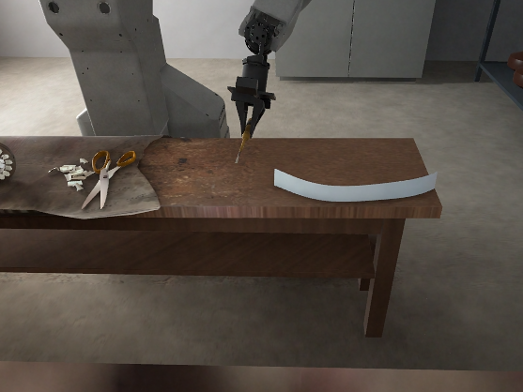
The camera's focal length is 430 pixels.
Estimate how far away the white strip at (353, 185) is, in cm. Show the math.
Physical size: about 34.2 cm
Endpoints: (274, 184), (434, 187)
Size in the image = sqrt((434 - 274)^2 + (187 - 184)^2) = 160 px
Depth = focal length * physical size / size in the image = 430 * 34.2 / 160 = 91.9 cm
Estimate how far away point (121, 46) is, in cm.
110.3
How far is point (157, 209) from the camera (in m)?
0.85
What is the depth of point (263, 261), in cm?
103.1
